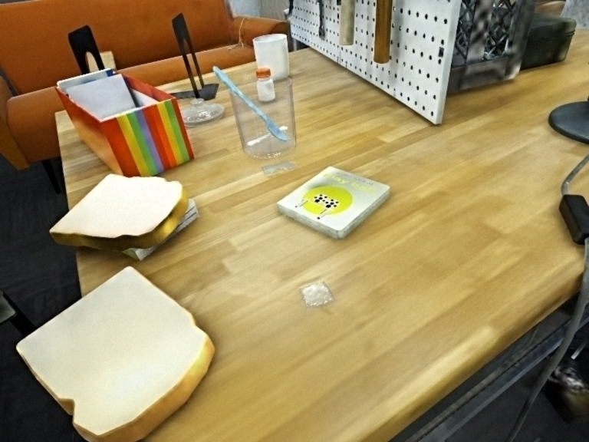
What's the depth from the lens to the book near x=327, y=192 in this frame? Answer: 42.2 cm
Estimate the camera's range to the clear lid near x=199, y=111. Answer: 66.9 cm
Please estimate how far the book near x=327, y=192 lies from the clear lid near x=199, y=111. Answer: 37.0 cm
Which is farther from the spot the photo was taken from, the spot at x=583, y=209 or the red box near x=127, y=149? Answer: the red box near x=127, y=149
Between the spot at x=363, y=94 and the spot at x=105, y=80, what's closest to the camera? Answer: the spot at x=105, y=80
